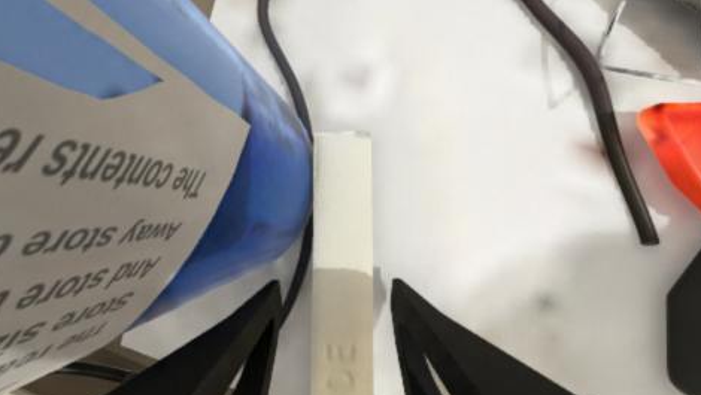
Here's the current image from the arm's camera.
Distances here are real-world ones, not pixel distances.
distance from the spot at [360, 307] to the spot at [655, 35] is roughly 15.7cm
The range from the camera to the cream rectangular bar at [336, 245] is 10.7cm.
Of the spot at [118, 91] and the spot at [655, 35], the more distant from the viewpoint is the spot at [655, 35].
